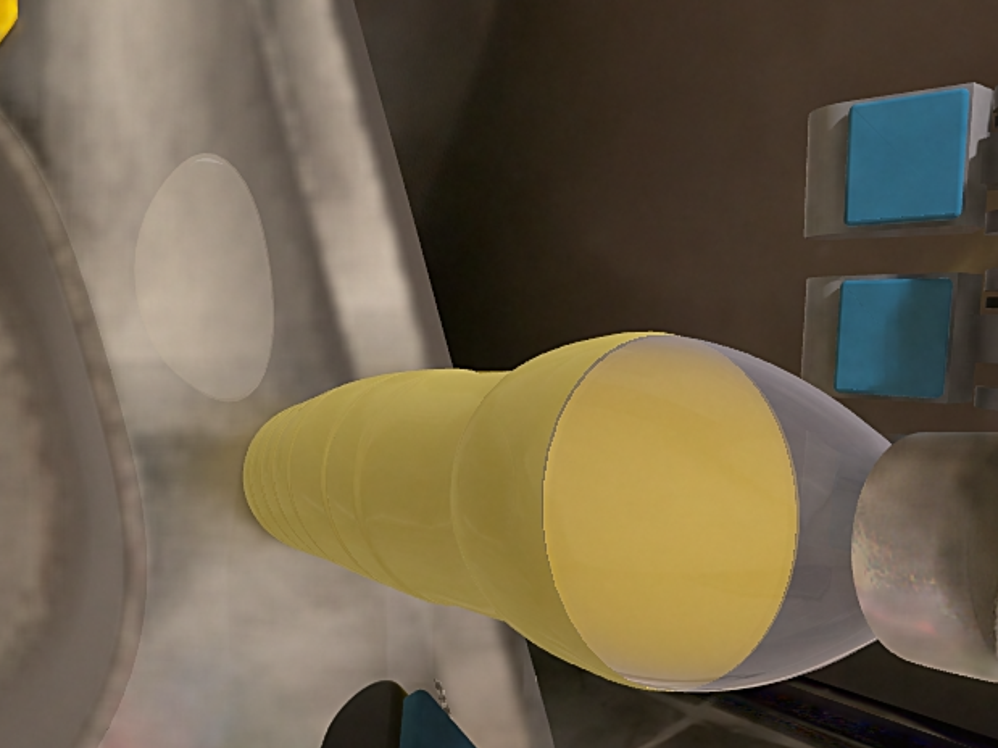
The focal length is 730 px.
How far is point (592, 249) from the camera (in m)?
0.347
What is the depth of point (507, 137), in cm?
37.9
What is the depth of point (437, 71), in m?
0.414
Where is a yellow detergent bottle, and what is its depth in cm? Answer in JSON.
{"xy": [686, 540], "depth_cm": 9.2}
